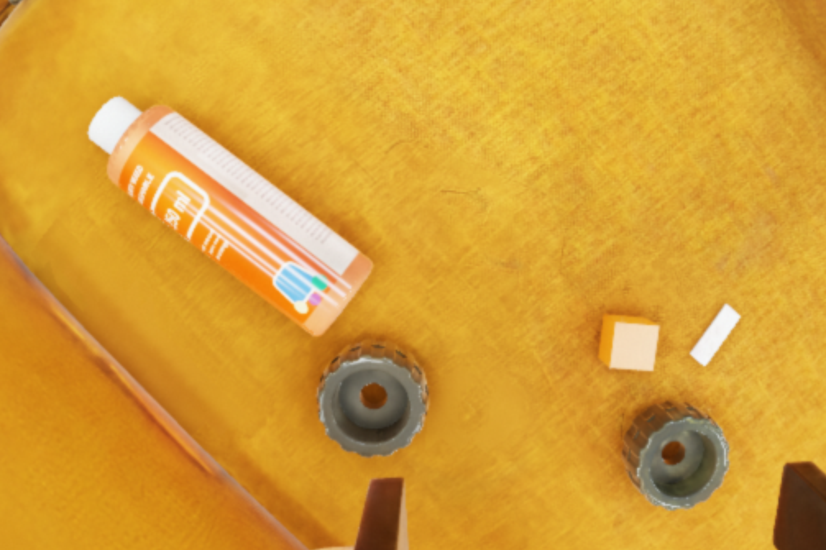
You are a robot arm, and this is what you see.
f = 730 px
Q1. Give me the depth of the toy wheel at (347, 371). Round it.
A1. 0.38 m

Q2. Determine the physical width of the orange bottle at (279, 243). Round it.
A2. 0.05 m

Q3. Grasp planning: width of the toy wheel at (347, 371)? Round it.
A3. 0.06 m

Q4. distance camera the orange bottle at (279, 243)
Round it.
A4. 0.34 m

